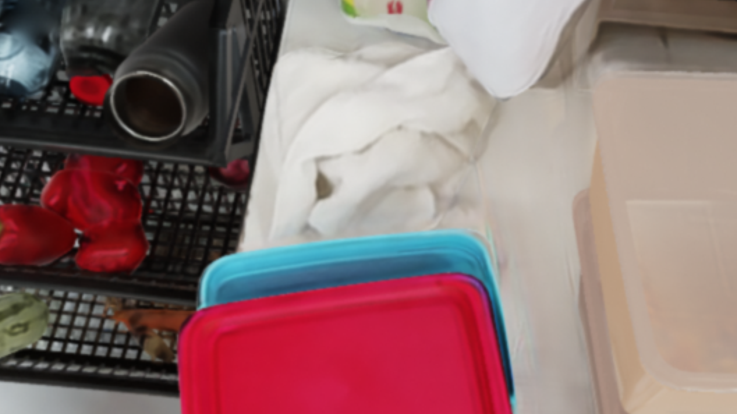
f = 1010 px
[request] Which of pixel (x=291, y=365) or the carrot at (x=162, y=315) is the shorter distance from the camera?
[reply] Pixel (x=291, y=365)
[request] Which of the red pepper at (x=18, y=230) or pixel (x=440, y=82) is the shorter distance from the camera?
[reply] Pixel (x=440, y=82)
[request] Which of pixel (x=360, y=322) or the courgette at (x=28, y=317) is the shorter distance from the camera?
[reply] Pixel (x=360, y=322)
[request] Which of pixel (x=36, y=219) or pixel (x=340, y=329) is the shorter distance from the camera?
[reply] Pixel (x=340, y=329)
[request] Which of pixel (x=463, y=141) or pixel (x=234, y=279) is the shorter distance from the camera?
[reply] Pixel (x=234, y=279)
